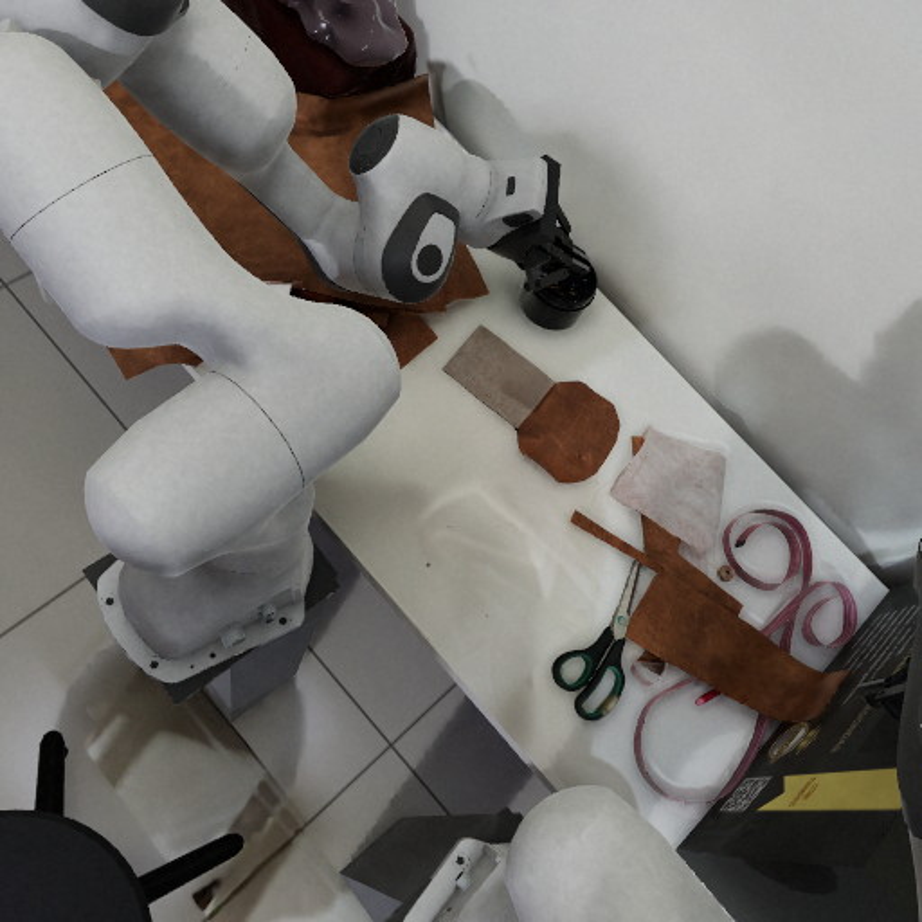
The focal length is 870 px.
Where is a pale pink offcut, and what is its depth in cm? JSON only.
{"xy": [656, 490], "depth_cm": 109.1}
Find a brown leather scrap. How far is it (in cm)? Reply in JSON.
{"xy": [685, 614], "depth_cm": 103.6}
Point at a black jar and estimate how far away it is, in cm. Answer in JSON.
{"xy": [539, 307], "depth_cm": 111.8}
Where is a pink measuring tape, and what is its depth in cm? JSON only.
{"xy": [787, 611], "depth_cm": 106.6}
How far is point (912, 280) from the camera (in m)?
0.857
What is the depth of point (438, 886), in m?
0.859
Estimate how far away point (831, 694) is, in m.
0.966
